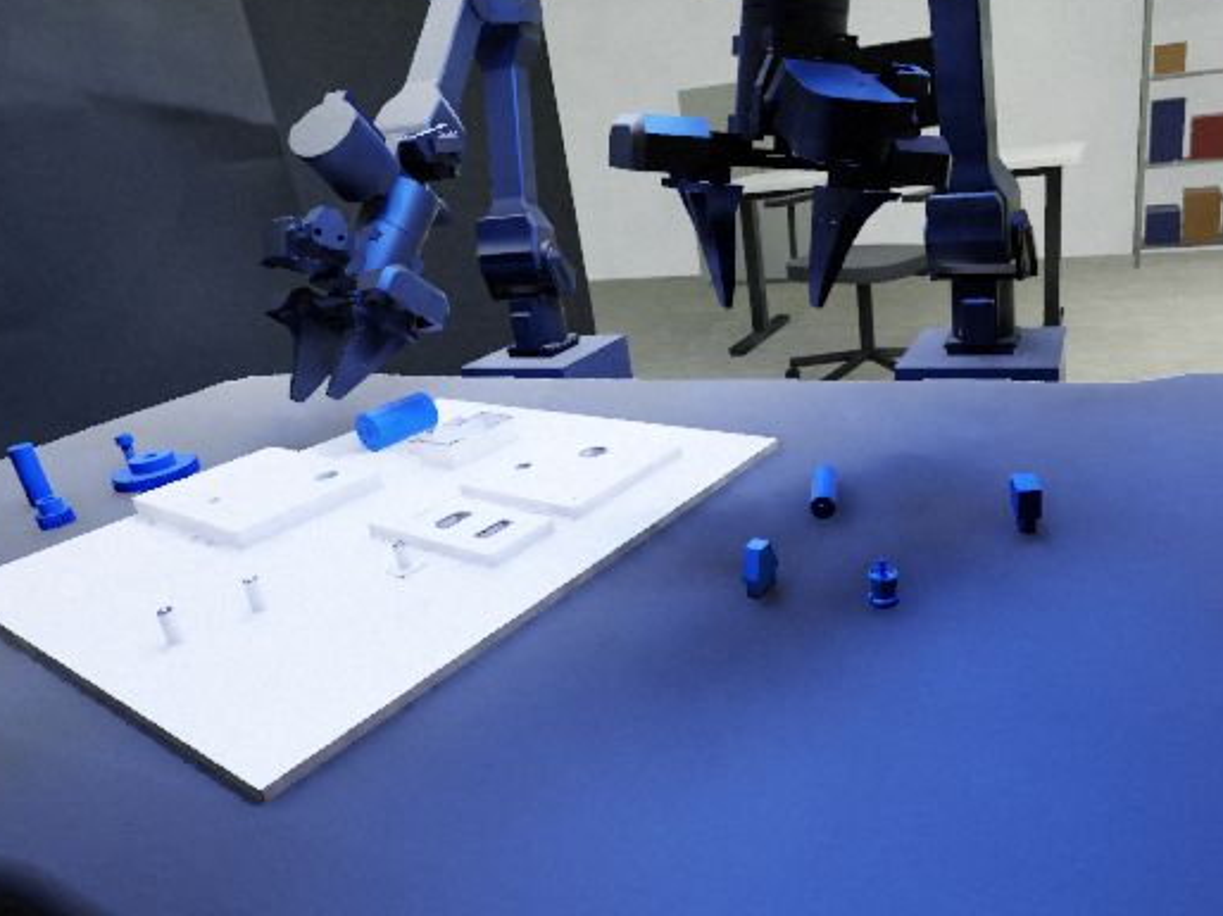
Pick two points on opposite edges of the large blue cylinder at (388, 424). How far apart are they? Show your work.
Actual span ≈ 6.4 cm
Edges: (359, 436), (435, 406)
Apparent span = √((435 - 359)² + (436 - 406)²) = 82 px
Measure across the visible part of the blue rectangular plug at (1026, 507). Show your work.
Actual span ≈ 3.2 cm
Edges: (1026, 473), (1026, 534)
Apparent span = 534 - 473 = 61 px
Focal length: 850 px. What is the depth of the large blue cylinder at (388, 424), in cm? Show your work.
Depth = focal length × actual span / apparent span = 850 × 6.4 / 82 = 66.3 cm
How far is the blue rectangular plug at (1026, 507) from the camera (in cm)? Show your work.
Depth = focal length × actual span / apparent span = 850 × 3.2 / 61 = 44.6 cm
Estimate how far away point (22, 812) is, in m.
0.330
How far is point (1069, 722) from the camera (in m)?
0.315
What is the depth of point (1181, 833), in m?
0.263
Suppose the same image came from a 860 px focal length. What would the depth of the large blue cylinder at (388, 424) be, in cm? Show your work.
Depth = focal length × actual span / apparent span = 860 × 6.4 / 82 = 67.1 cm
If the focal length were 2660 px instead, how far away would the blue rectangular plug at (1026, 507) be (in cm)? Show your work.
Depth = focal length × actual span / apparent span = 2660 × 3.2 / 61 = 139.5 cm
